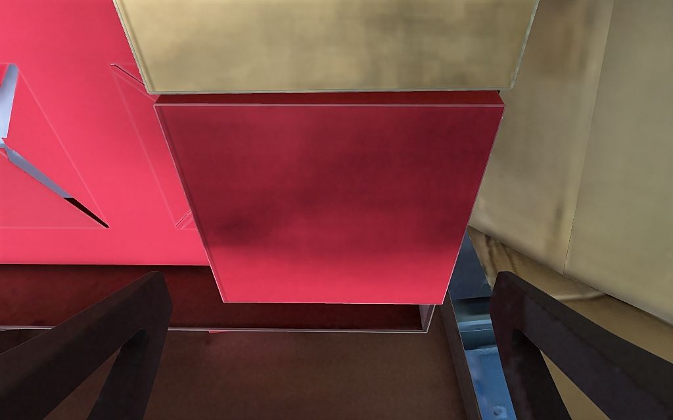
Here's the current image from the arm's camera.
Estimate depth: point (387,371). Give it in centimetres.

roughly 36.1cm

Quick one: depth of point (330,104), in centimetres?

roughly 8.9cm

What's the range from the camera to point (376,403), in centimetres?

roughly 34.7cm

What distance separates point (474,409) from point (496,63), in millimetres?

roughly 325mm

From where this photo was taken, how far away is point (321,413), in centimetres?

roughly 34.0cm

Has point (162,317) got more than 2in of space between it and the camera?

yes

